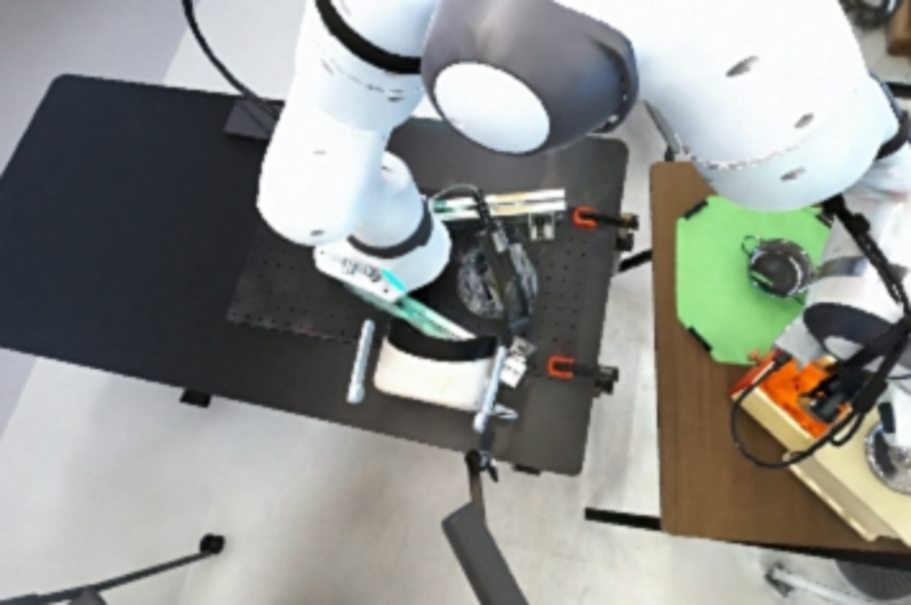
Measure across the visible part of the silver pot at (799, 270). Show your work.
Real size: about 9.8 cm
Edge pixels: (769, 296), (782, 239)
Size in the image = sqrt((782 - 769)^2 + (296 - 239)^2) = 58 px
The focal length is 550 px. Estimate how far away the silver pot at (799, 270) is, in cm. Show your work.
Depth = focal length * real size / size in the image = 550 * 9.8 / 58 = 92.9 cm
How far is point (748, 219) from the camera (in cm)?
95.5
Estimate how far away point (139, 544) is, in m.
1.575
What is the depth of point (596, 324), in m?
0.911
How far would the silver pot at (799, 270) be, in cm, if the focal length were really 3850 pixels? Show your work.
Depth = focal length * real size / size in the image = 3850 * 9.8 / 58 = 650.5 cm
